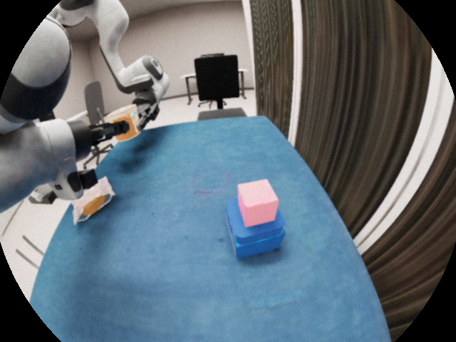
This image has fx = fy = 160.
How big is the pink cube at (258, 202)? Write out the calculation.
Physical span ≈ 4.9 cm
Opposite edges: (254, 181), (262, 223)
Span in the image = √((262 - 254)² + (223 - 181)²) = 43 px
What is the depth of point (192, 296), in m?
0.156
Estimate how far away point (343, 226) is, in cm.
21.1
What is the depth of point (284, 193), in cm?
28.4
